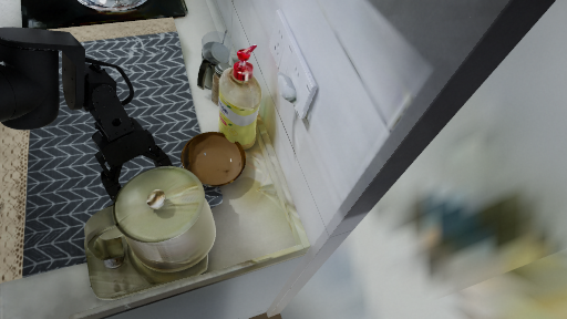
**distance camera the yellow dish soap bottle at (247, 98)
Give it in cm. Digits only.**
76.8

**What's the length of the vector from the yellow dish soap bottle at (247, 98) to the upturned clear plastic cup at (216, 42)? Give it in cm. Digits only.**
21.9

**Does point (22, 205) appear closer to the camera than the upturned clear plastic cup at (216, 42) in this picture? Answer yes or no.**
yes

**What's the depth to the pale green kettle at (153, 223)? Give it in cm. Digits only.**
59.3

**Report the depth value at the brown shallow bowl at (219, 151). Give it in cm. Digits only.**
90.4

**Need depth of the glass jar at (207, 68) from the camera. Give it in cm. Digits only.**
91.4

